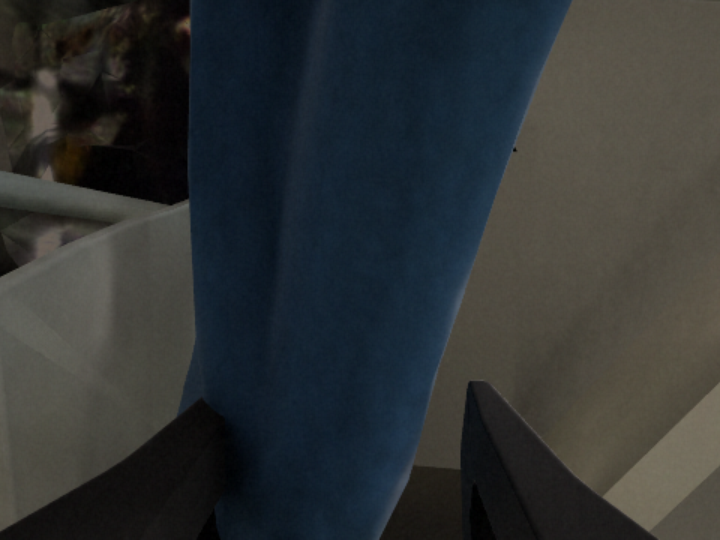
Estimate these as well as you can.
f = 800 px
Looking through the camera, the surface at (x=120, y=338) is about 109 cm away.
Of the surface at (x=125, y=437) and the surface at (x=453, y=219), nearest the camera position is the surface at (x=453, y=219).
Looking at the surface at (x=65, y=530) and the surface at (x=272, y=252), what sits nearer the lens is the surface at (x=65, y=530).
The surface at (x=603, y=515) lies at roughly 7 cm from the camera.
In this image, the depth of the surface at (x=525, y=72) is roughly 6 cm.
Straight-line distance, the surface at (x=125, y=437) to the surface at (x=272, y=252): 110 cm.
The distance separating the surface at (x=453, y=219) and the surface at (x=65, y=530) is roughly 4 cm.
